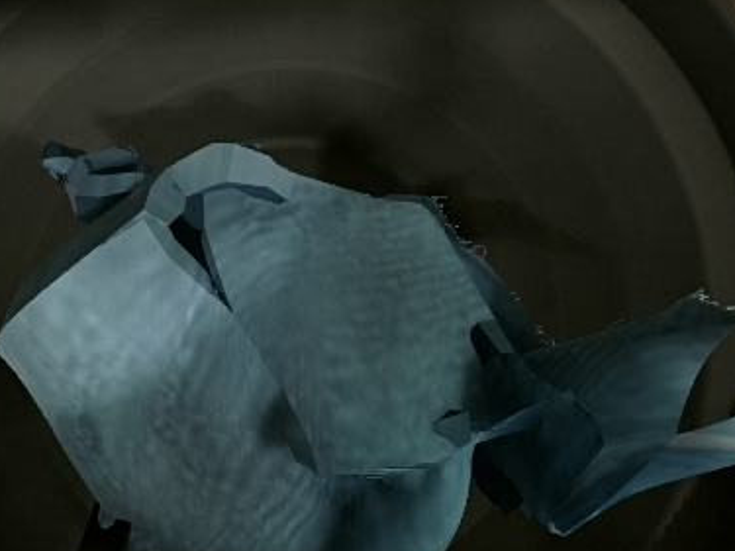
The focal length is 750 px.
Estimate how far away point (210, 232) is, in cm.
11.1
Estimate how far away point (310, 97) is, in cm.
25.5
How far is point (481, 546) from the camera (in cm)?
19.0
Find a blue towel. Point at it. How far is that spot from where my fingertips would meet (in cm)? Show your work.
Where the fingertips would meet: pixel (261, 516), depth ≈ 13.3 cm
Blue towel: pixel (322, 465), depth ≈ 9.6 cm
Ahead = object depth - fingertip depth = 9.6 - 13.3 = -3.7 cm
Right of the fingertips ≈ 0.9 cm
Down from the fingertips ≈ -2.1 cm
Total distance = √(ahead² + right² + down²) = √((-3.7)² + 0.9² + (-2.1)²) = 4.3 cm
